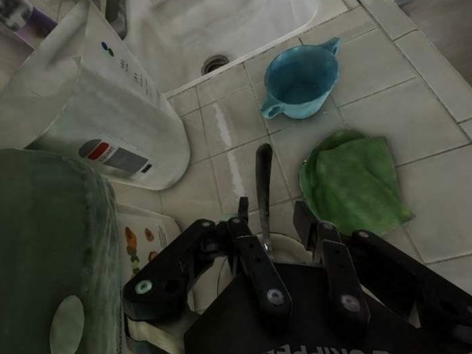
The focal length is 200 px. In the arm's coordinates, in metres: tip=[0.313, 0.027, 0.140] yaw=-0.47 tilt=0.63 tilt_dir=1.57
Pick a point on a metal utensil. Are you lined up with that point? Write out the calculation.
Metal utensil: pixel (262, 173)
Spot straight below the gripper: (284, 216)
Offset right in the image ≈ -0.015 m
Offset up in the image ≈ 0.041 m
Image right, in the arm's axes = (cos(yaw), sin(yaw)) = (cos(-0.47), sin(-0.47)) = (0.892, -0.453)
Image up, in the arm's axes = (-sin(yaw), cos(yaw)) = (0.453, 0.892)
Move = offset right · image right + offset up · image up = -0.015 · (0.892, -0.453) + 0.041 · (0.453, 0.892) = (0.005, 0.043) m
Goal = tip + move = (0.313, 0.027) + (0.005, 0.043) = (0.318, 0.070) m
Length of the move = √(0.005² + 0.043²) = 0.043 m
Lined up (within 0.02 m)? 0.043 ≥ 0.02, so no
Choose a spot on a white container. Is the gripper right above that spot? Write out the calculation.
White container: pixel (56, 90)
Spot straight below the gripper: (284, 216)
Offset right in the image ≈ -0.275 m
Offset up in the image ≈ 0.140 m
Image right, in the arm's axes = (cos(yaw), sin(yaw)) = (cos(-0.47), sin(-0.47)) = (0.892, -0.453)
Image up, in the arm's axes = (-sin(yaw), cos(yaw)) = (0.453, 0.892)
Move = offset right · image right + offset up · image up = -0.275 · (0.892, -0.453) + 0.140 · (0.453, 0.892) = (-0.182, 0.249) m
Goal = tip + move = (0.313, 0.027) + (-0.182, 0.249) = (0.131, 0.276) m
Length of the move = √((-0.182)² + 0.249²) = 0.308 m
Lined up (within 0.02 m)? 0.308 ≥ 0.02, so no
